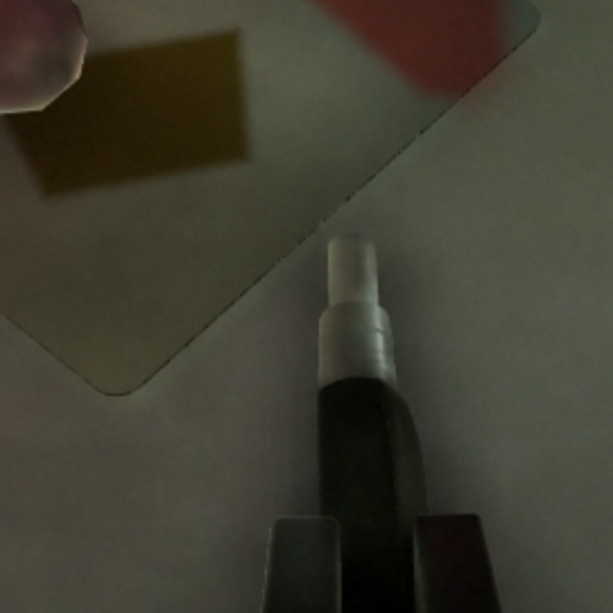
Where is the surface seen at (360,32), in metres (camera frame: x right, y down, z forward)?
(0.008, -0.043, 0.227)

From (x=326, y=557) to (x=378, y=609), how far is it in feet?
0.04

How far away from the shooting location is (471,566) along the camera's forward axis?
145mm

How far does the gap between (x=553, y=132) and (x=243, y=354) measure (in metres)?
0.06

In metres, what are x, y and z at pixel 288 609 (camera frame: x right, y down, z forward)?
(-0.002, 0.028, 0.137)

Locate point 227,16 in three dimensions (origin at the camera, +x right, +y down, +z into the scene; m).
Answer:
(-0.012, -0.046, 0.230)

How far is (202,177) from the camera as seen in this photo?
212mm

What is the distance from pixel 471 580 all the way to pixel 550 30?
11.3 cm

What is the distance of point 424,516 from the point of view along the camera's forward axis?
6.15 inches

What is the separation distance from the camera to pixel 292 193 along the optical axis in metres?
0.21

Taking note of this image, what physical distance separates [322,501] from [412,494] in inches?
0.42

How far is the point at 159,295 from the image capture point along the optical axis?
0.20m

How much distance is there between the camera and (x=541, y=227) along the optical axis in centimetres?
20.8

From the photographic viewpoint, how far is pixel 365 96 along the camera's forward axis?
0.721 ft

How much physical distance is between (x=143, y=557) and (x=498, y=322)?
0.185ft

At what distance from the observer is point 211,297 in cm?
20.1

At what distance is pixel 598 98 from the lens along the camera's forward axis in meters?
0.22
